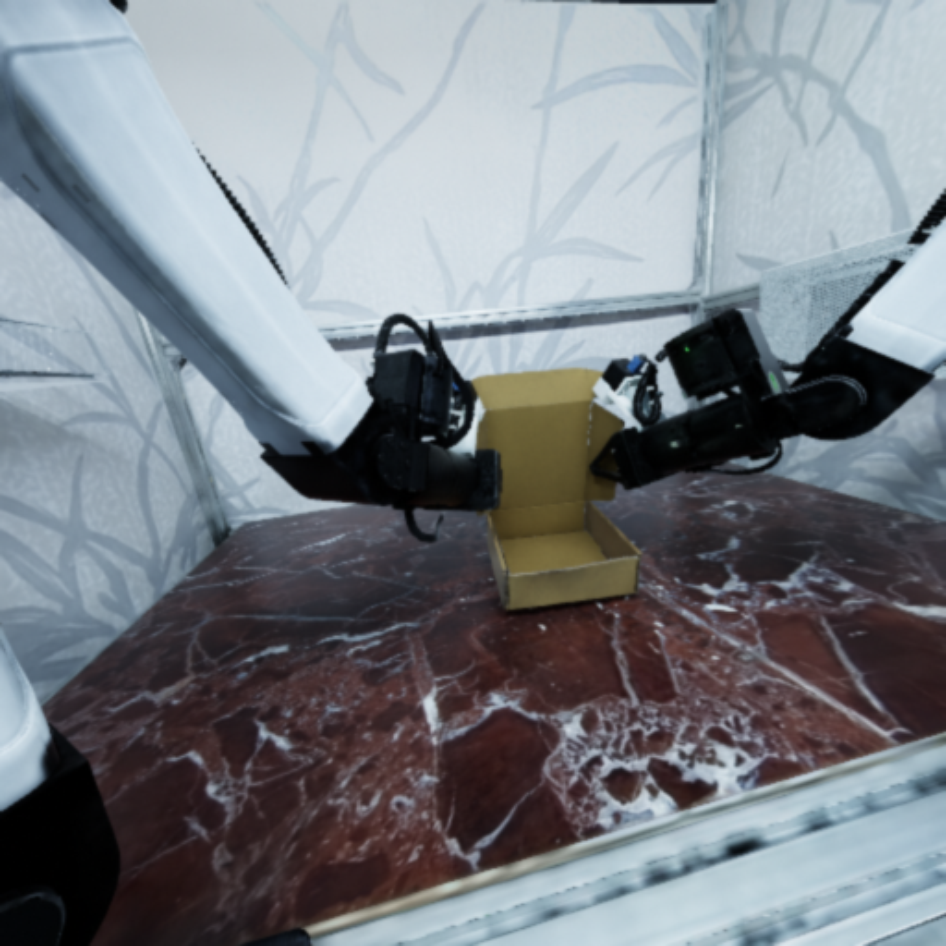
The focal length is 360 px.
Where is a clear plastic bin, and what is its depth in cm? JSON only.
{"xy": [21, 368], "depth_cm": 36.6}
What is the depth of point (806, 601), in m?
0.382
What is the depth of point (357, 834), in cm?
23.2
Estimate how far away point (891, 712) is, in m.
0.265
